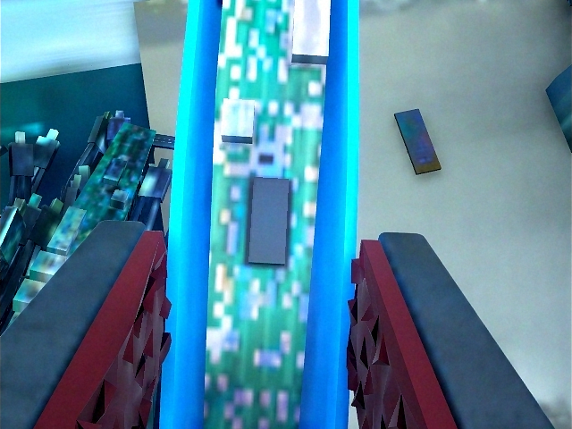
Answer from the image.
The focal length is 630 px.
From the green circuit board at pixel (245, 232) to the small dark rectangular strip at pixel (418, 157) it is 0.20 m.
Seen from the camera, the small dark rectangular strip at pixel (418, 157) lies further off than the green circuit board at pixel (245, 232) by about 0.19 m.
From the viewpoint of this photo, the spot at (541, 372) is 0.24 m away.
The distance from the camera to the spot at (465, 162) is 0.27 m.
